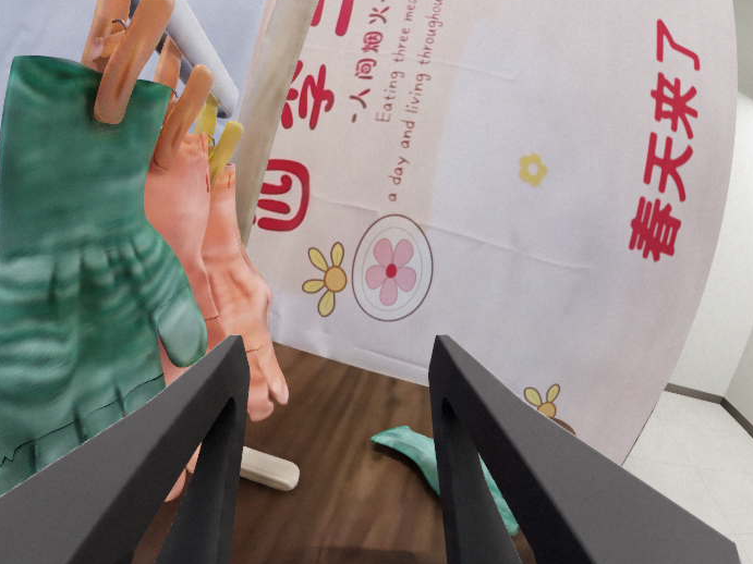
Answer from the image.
fingers to the surface at (251, 97) forward along the gripper's pointing direction (mm) ... 212
the surface at (169, 126) from gripper fingertips (mm) ... 118
gap fingertips the surface at (129, 359) (mm) ... 102
fingertip-to-surface at (251, 97) lateral offset (mm) ... 66 to the left
